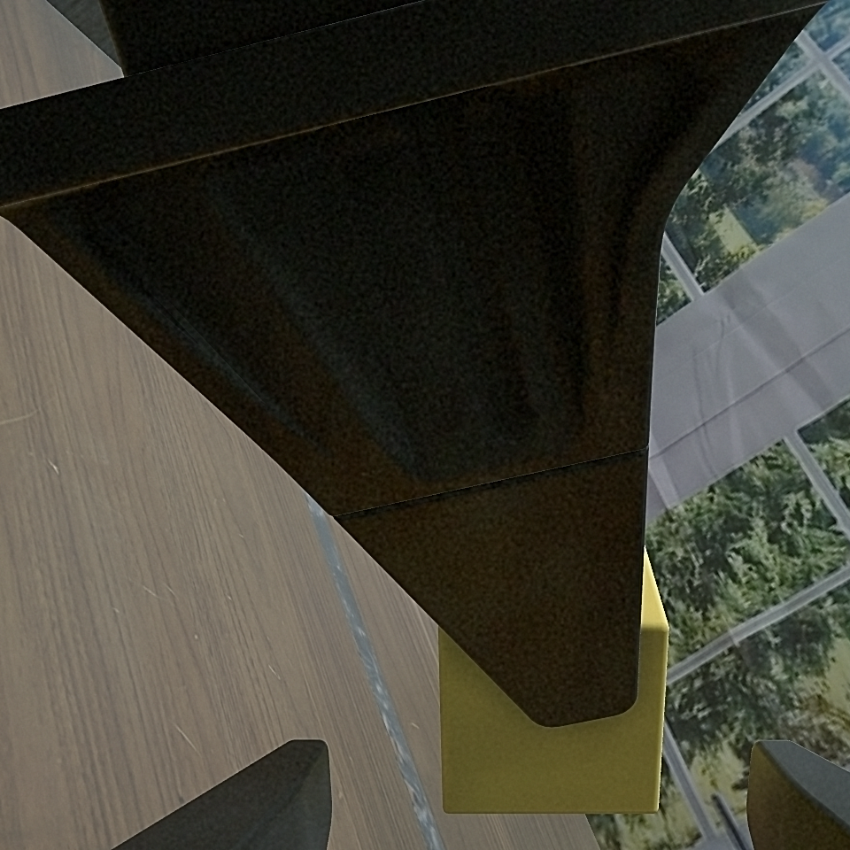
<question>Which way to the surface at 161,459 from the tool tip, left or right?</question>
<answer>It's left for the surface at 161,459.</answer>
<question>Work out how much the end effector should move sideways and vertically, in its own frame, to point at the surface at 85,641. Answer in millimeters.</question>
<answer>The in-plane displacement from the gripper axis to the surface at 85,641 amounts to 164 mm left and 134 mm down.</answer>
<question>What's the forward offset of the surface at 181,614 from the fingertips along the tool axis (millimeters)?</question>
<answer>310 mm in the pointing direction.</answer>
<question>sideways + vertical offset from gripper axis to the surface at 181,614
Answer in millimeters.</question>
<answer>Move the gripper 148 mm left and 158 mm down.</answer>
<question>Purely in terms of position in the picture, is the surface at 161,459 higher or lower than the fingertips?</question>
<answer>In the picture, the surface at 161,459 appears higher than the fingertips.</answer>
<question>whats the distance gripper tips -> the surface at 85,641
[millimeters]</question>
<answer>326 mm away.</answer>
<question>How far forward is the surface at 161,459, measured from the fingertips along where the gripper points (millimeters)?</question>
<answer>389 mm from the fingertips.</answer>
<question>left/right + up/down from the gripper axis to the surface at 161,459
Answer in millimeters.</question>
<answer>Aligning the claw with the surface at 161,459 in gripper coordinates takes 178 mm left and 115 mm down.</answer>
